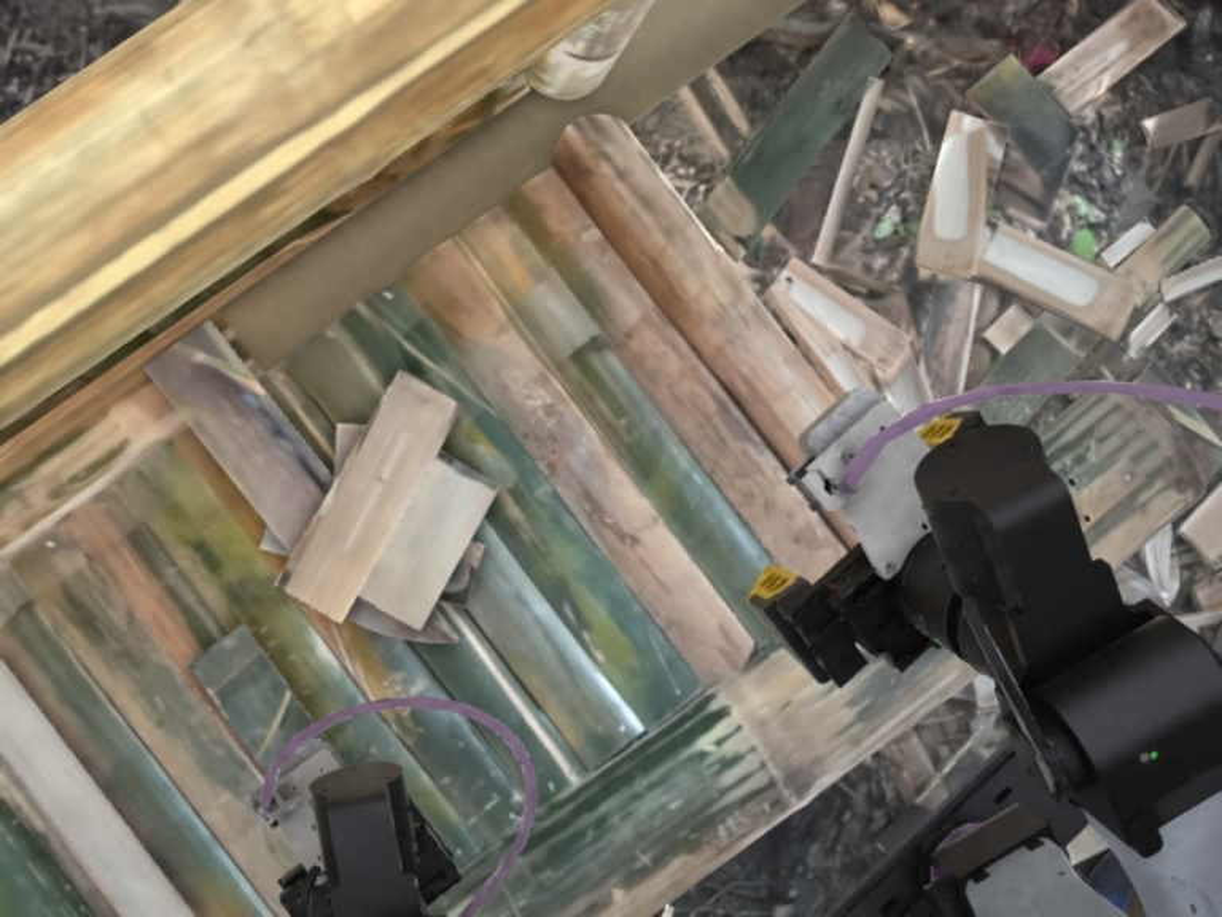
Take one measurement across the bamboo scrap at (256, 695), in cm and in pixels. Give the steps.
Actual size ~ 4.8 cm
Edge pixels: (226, 718), (283, 677)
Size in the image = sqrt((283 - 226)**2 + (718 - 677)**2) = 70 px
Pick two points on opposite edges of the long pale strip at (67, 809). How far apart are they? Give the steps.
Actual size ~ 4.0 cm
Edge pixels: (50, 823), (98, 786)
Size in the image = sqrt((98 - 50)**2 + (823 - 786)**2) = 61 px
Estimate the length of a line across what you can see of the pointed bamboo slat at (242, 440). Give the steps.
Actual size ~ 5.6 cm
Edge pixels: (217, 461), (281, 410)
Size in the image = sqrt((281 - 217)**2 + (461 - 410)**2) = 82 px
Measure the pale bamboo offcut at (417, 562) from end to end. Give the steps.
Actual size ~ 11.9 cm
Edge pixels: (388, 614), (470, 468)
Size in the image = sqrt((470 - 388)**2 + (614 - 468)**2) = 167 px
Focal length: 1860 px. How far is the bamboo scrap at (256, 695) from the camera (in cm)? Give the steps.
Distance from the camera = focal length * actual size / size in the image = 1860 * 4.8 / 70 = 127.5 cm
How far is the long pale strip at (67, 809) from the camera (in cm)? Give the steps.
Distance from the camera = focal length * actual size / size in the image = 1860 * 4.0 / 61 = 122.0 cm
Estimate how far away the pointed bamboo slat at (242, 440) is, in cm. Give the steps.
Distance from the camera = focal length * actual size / size in the image = 1860 * 5.6 / 82 = 127.0 cm
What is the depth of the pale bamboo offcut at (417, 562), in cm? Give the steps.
Distance from the camera = focal length * actual size / size in the image = 1860 * 11.9 / 167 = 132.5 cm
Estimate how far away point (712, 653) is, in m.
1.337
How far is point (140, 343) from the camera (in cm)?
124.5
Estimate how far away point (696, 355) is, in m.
1.345
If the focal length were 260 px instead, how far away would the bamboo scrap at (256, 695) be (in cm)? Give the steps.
Distance from the camera = focal length * actual size / size in the image = 260 * 4.8 / 70 = 17.8 cm
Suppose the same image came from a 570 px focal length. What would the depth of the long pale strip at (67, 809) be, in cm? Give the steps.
Distance from the camera = focal length * actual size / size in the image = 570 * 4.0 / 61 = 37.4 cm
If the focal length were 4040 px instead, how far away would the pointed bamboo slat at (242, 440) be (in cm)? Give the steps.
Distance from the camera = focal length * actual size / size in the image = 4040 * 5.6 / 82 = 275.9 cm
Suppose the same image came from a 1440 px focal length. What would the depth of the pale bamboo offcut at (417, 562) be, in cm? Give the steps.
Distance from the camera = focal length * actual size / size in the image = 1440 * 11.9 / 167 = 102.6 cm
